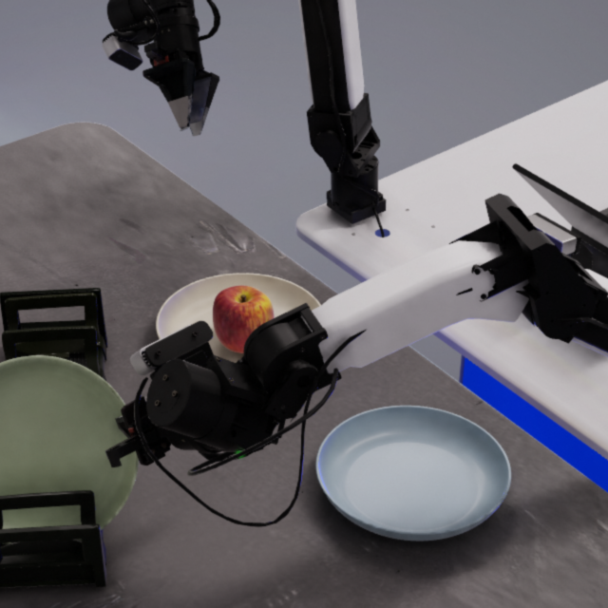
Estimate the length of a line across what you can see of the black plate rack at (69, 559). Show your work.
True size ≈ 9.1 cm
Opposite edges: (37, 493), (43, 586)
Apparent size = √((43 - 37)² + (586 - 493)²) = 93 px
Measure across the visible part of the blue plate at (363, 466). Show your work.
True size ≈ 19.8 cm
Opposite edges: (316, 473), (511, 473)
Apparent size = 511 - 316 = 195 px
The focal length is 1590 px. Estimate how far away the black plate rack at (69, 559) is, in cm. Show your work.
Depth = focal length × true size / apparent size = 1590 × 9.1 / 93 = 155.6 cm
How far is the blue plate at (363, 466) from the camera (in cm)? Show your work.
Depth = focal length × true size / apparent size = 1590 × 19.8 / 195 = 161.4 cm
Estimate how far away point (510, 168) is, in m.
2.132
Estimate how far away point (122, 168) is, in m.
2.170
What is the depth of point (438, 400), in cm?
174.8
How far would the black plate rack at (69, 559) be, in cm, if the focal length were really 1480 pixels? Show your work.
Depth = focal length × true size / apparent size = 1480 × 9.1 / 93 = 144.8 cm
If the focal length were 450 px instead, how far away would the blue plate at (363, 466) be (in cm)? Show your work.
Depth = focal length × true size / apparent size = 450 × 19.8 / 195 = 45.7 cm
